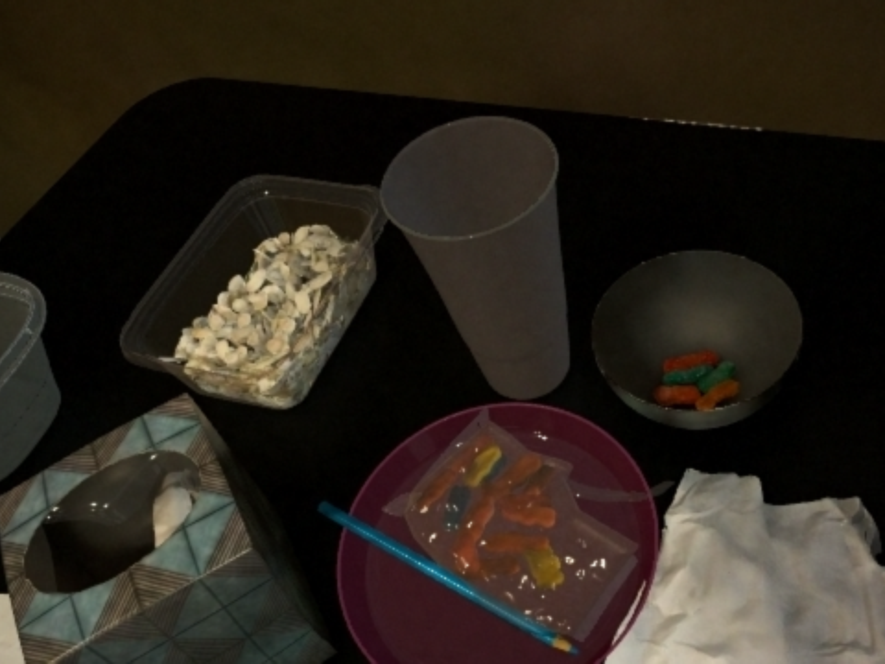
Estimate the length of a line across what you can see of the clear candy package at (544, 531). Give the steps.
True size ≈ 13.8 cm
Edges: (424, 475), (630, 571)
Size in pixels = √((630 − 424)² + (571 − 475)²) = 227 px
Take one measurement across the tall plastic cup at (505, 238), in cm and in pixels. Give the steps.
True size ≈ 15.8 cm
Edges: (438, 127), (569, 343)
Size in pixels = √((569 − 438)² + (343 − 127)²) = 253 px
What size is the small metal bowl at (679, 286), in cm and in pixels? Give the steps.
True size ≈ 12.4 cm
Edges: (591, 340), (801, 340)
Size in pixels = 801 − 591 = 210 px
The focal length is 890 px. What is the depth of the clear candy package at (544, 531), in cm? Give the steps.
Depth = focal length × true size ÷ size in pixels = 890 × 13.8 ÷ 227 = 54.1 cm
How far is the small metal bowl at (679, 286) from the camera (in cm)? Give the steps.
Depth = focal length × true size ÷ size in pixels = 890 × 12.4 ÷ 210 = 52.6 cm
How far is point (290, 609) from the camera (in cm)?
45.3
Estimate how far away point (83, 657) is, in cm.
40.1
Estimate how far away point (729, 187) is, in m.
0.68
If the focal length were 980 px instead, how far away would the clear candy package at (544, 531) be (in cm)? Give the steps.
Depth = focal length × true size ÷ size in pixels = 980 × 13.8 ÷ 227 = 59.6 cm
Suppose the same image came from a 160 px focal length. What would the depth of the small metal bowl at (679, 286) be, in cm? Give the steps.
Depth = focal length × true size ÷ size in pixels = 160 × 12.4 ÷ 210 = 9.4 cm
